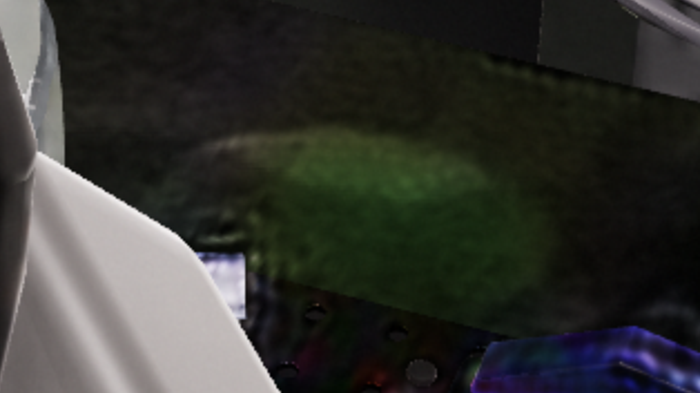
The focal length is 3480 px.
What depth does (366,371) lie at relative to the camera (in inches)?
39.84

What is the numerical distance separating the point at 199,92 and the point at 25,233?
81.7 centimetres

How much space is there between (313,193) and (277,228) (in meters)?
0.020

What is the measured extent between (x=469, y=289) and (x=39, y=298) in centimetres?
73.0

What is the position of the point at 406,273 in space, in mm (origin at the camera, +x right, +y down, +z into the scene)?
(17, 23, 1062)

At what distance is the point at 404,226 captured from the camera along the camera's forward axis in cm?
107.7

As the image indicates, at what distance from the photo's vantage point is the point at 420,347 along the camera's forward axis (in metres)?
1.020

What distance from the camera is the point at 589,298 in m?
1.056

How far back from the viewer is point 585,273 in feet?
3.492

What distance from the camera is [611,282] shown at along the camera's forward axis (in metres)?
1.062

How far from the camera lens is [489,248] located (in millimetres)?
1071

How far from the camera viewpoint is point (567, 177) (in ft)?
3.597

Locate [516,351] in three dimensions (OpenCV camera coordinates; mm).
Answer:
(47, 44, 979)

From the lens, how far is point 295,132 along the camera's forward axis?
43.63 inches

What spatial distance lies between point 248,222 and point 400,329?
0.244ft

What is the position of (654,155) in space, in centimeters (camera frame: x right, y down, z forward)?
(9.7, -1.3, 110.5)
